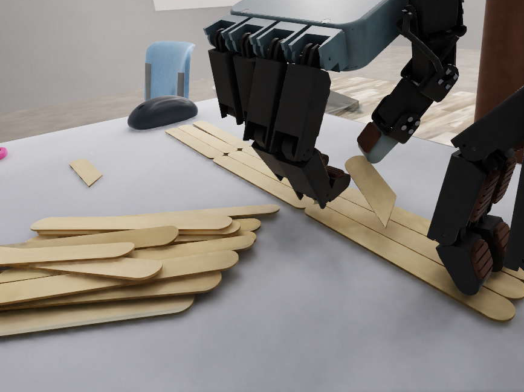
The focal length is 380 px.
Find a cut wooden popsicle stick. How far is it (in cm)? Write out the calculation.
Position in the image: (359, 172)
Endpoints: (363, 196), (385, 181)
Apparent size = √((385 - 363)² + (196 - 181)²) = 27 px
Physical size ≈ 1.8 cm
Distance = focal length × physical size / apparent size = 380 × 1.8 / 27 = 25.3 cm
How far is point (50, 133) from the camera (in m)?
0.541
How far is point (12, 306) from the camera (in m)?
0.201
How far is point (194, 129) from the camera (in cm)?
50.0
